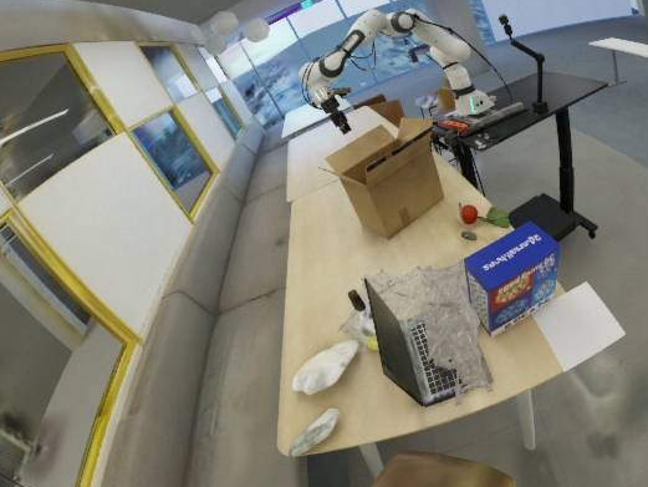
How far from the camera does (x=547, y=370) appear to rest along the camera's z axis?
1.940ft

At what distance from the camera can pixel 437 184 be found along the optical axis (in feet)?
4.115

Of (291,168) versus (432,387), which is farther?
(291,168)

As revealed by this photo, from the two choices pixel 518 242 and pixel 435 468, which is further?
pixel 435 468

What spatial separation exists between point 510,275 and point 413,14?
1202mm

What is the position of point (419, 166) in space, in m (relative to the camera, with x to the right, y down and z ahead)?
(0.378, -0.303, 1.181)

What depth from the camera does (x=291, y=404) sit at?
848 millimetres

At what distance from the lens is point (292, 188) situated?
211.5 centimetres

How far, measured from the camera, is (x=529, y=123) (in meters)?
1.225

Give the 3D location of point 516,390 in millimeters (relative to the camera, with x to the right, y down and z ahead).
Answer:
(466, 339, 599)

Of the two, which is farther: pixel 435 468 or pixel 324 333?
pixel 324 333

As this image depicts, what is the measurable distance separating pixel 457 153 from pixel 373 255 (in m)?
0.710

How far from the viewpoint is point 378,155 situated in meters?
1.321

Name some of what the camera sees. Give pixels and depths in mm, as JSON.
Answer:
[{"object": "translucent plastic packing", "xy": [455, 324], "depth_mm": 796}, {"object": "white bag", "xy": [328, 363], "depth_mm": 835}, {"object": "brown box", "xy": [393, 181], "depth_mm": 1154}, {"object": "laptop computer", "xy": [411, 345], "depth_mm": 828}]

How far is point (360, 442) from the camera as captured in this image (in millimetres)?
675

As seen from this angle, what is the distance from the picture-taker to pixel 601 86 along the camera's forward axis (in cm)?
120.1

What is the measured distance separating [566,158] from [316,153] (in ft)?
6.341

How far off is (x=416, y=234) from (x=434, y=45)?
3.002 feet
